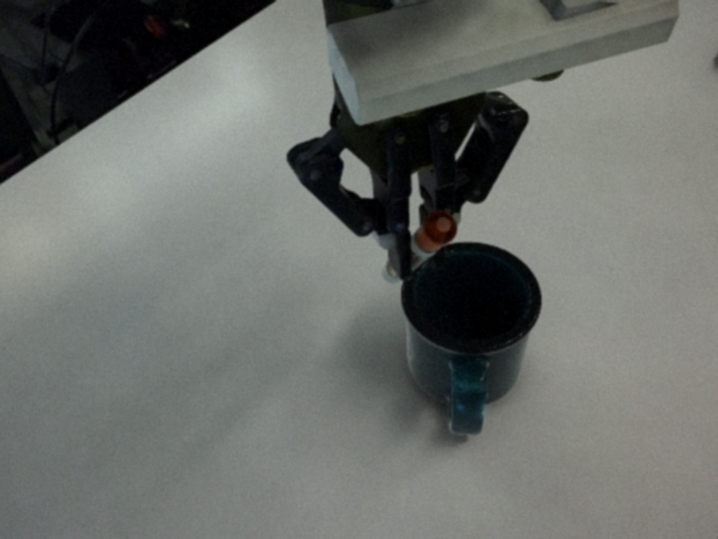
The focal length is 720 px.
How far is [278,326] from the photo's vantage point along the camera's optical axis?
25.29 inches

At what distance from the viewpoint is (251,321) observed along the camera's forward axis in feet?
2.126

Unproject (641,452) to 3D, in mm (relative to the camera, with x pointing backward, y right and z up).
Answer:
(-547, 214, -138)

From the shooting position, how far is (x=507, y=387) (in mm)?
569

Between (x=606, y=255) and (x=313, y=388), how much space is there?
0.301 meters

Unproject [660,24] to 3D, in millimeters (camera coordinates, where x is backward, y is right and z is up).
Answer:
(-280, 117, 95)

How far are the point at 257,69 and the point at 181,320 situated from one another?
0.389m

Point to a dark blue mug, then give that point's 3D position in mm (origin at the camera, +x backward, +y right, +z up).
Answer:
(477, 364), at (-511, 84, -67)

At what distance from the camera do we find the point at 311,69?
895 millimetres

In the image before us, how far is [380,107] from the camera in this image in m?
0.257

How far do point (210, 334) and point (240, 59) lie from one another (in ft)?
1.407

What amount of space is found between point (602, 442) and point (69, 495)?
1.353ft

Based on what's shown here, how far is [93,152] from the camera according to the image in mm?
816

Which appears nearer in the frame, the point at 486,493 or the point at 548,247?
the point at 486,493

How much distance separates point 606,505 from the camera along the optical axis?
20.56 inches

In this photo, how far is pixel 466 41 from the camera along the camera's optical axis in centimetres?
26.1

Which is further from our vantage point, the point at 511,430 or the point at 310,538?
the point at 511,430

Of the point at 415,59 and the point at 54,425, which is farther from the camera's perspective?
the point at 54,425
